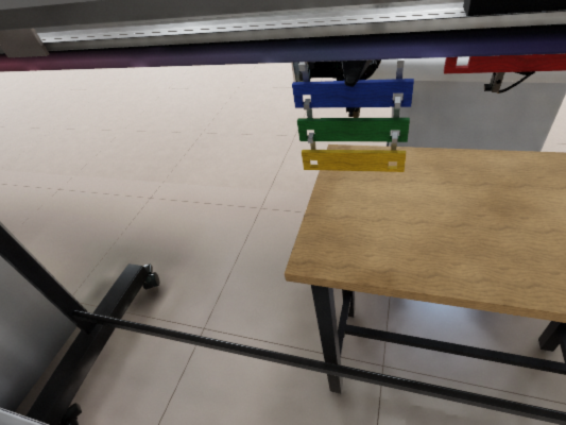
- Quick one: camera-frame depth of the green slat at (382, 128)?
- The camera is 50.1 cm from the green slat at (382, 128).
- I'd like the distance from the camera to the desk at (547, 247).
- It's 51.6 cm away.
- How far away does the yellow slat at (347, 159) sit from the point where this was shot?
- Estimated at 55.5 cm.
